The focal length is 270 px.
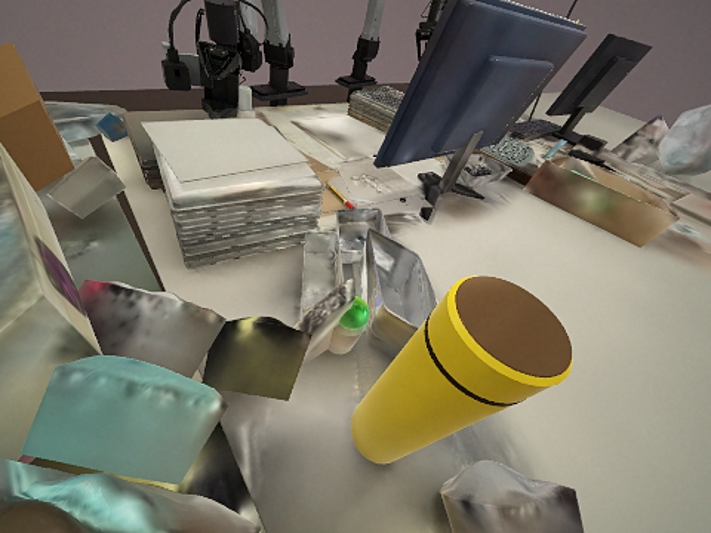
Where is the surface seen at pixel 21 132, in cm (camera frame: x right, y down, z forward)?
(-39.2, -15.6, 28.2)

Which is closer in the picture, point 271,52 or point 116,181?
point 116,181

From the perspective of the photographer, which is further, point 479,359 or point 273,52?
point 273,52

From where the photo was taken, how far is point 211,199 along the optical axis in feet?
1.05

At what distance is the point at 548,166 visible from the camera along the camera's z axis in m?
0.77

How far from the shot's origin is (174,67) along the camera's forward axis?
462mm

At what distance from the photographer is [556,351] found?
136 mm

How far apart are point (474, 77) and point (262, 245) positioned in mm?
447

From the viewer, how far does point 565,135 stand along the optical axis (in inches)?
52.10

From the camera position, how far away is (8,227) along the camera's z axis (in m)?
0.16

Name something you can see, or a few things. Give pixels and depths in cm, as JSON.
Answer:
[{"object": "small cardboard box", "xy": [605, 200], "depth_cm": 73.7}, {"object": "yellow bottle", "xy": [501, 342], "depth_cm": 13.1}, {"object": "monitor", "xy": [522, 48], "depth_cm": 50.3}, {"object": "white rectangular panel", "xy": [205, 148], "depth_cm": 38.7}]

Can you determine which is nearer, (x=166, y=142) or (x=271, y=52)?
(x=166, y=142)

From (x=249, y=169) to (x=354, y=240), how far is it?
0.695 feet

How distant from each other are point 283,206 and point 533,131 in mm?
1278

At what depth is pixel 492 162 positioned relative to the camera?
850mm

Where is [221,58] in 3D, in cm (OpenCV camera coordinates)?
(-24.4, -37.0, 46.8)

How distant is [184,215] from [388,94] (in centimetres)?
92.4

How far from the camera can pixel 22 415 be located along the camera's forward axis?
145 millimetres
